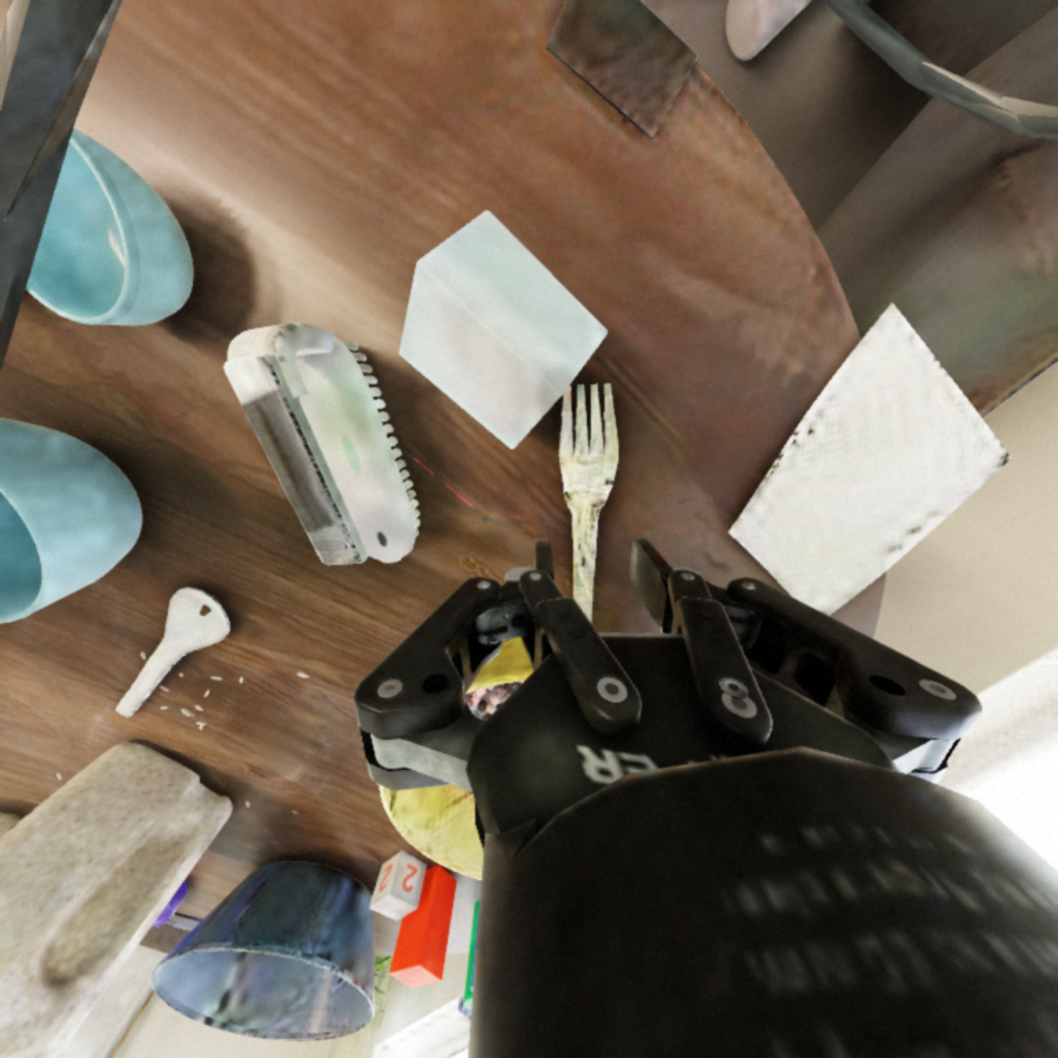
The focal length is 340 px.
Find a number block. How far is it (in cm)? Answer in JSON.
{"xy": [389, 889], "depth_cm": 28.4}
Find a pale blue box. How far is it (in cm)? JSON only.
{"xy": [500, 328], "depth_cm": 9.4}
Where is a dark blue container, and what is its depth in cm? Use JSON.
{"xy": [295, 980], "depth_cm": 32.9}
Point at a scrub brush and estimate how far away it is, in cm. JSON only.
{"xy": [287, 385], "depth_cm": 11.3}
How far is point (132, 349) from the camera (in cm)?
16.4
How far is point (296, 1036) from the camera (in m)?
0.307
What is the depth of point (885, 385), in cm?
16.6
